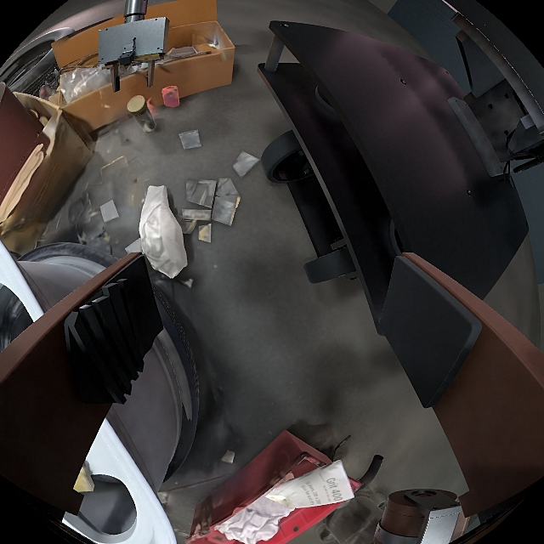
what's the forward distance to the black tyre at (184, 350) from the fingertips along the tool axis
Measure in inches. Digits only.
8.9
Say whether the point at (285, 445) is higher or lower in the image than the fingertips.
Lower.
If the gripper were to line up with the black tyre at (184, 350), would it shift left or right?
left
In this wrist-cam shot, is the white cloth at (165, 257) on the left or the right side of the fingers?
left
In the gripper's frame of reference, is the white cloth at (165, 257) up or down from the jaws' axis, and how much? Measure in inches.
down 4.2
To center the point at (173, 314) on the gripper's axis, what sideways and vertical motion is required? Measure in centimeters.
left 19.6, down 22.1
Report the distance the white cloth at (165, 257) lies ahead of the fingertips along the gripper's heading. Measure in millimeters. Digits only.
315
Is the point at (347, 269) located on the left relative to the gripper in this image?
No.
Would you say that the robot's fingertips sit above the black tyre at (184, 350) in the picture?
Yes.
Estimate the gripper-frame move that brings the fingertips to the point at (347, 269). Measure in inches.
right 5.1, down 5.0, forward 11.9
